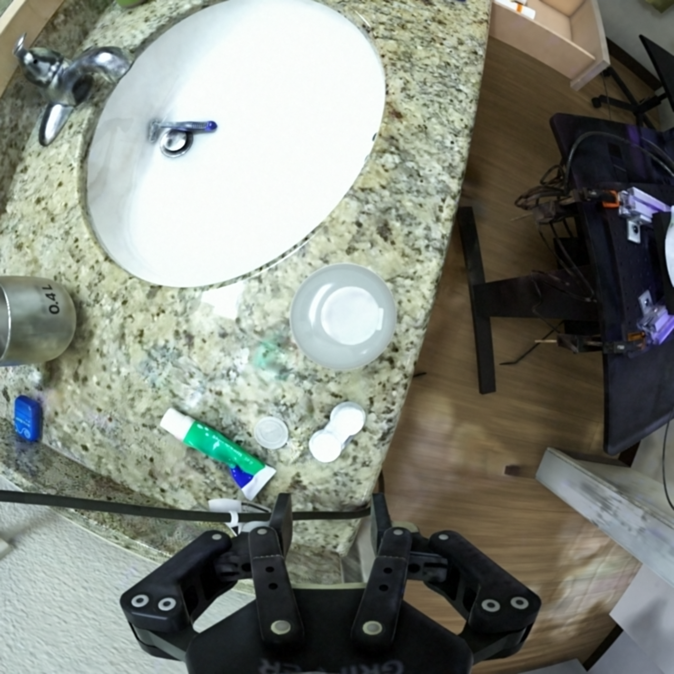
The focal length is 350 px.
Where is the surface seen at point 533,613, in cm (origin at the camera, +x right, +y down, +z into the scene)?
(6.1, 8.6, 7.1)

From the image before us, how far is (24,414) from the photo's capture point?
28.5cm

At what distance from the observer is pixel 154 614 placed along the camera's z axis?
72mm

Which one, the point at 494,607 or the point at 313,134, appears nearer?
the point at 494,607

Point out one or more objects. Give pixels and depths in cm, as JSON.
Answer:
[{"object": "green tube", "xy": [239, 465], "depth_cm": 30.3}, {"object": "faucet", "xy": [52, 66], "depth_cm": 20.7}]

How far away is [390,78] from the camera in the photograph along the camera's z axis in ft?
0.982

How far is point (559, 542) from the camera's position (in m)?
1.267

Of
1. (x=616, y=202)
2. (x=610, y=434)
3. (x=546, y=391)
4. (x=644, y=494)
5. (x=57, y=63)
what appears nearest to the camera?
(x=57, y=63)

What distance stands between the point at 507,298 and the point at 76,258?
0.957 meters

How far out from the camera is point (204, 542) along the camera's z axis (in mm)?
116

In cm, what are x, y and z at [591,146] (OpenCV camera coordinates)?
(44.9, -33.7, 43.0)

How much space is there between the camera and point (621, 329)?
1.486ft

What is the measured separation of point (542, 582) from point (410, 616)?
2.015 metres

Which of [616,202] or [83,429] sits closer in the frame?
[83,429]

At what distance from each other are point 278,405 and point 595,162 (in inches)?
25.00

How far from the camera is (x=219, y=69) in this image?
40.5cm

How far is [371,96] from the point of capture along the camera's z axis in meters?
0.353

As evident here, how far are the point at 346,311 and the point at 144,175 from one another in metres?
0.476
